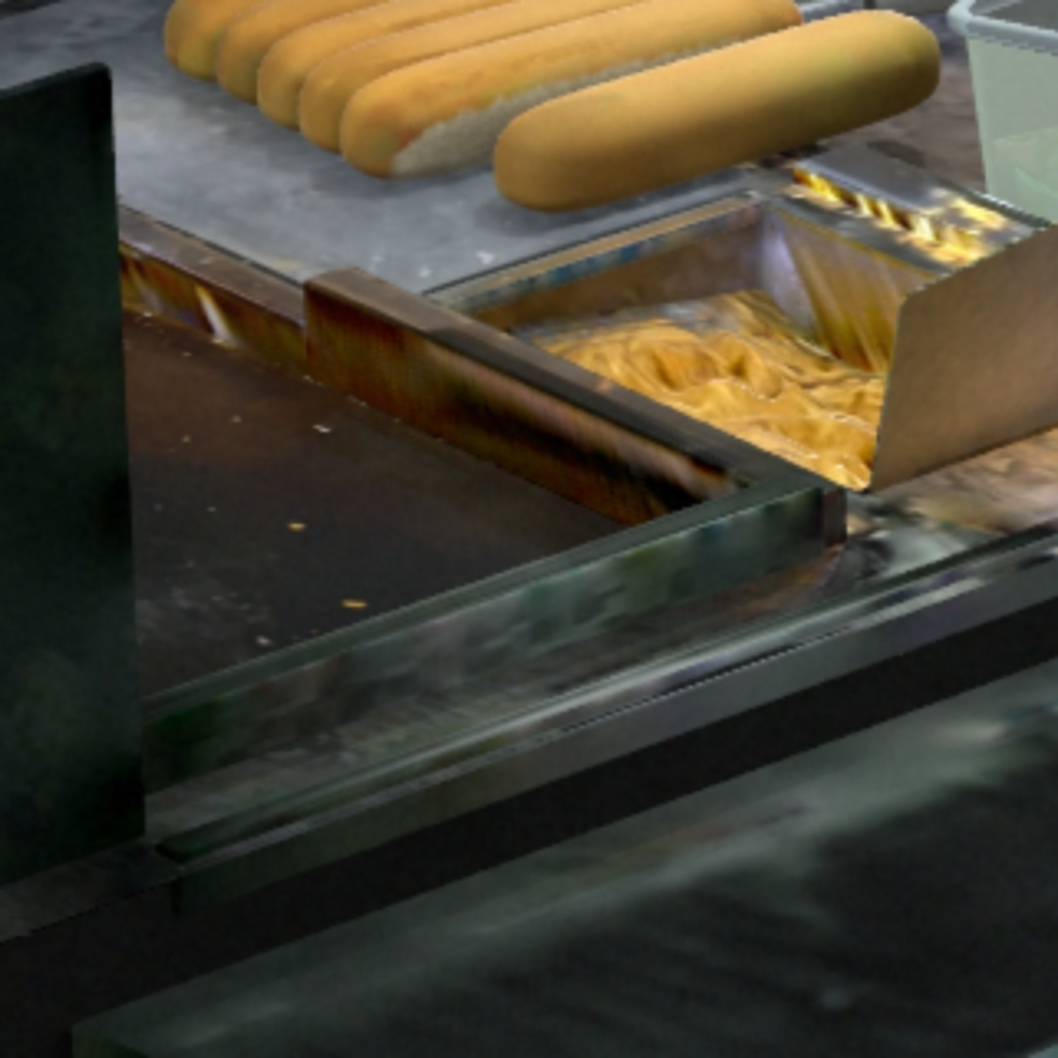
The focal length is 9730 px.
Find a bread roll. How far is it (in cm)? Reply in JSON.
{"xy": [575, 153], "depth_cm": 405.1}
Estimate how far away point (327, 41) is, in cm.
414.4
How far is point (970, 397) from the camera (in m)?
3.817
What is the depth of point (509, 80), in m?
4.110
